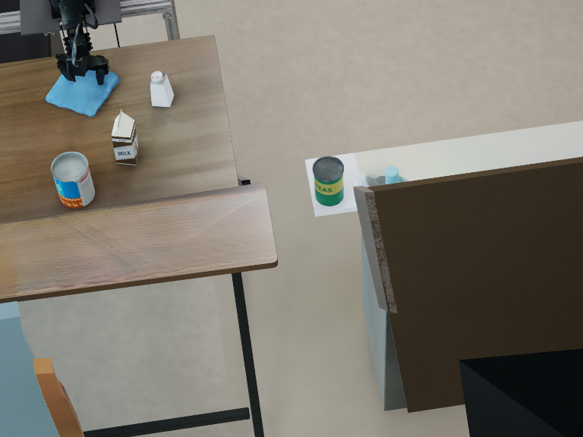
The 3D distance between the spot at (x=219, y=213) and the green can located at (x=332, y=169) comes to 1 foot.
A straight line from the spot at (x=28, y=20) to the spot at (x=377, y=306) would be 3 feet long.
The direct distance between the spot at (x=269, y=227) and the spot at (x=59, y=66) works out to 2 feet.
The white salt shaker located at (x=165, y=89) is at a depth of 8 feet.
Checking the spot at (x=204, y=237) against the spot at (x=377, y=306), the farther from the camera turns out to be the spot at (x=377, y=306).
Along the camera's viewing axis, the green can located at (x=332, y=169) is 9 feet out.
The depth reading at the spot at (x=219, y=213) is 8 feet.
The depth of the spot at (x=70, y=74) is 8 feet.
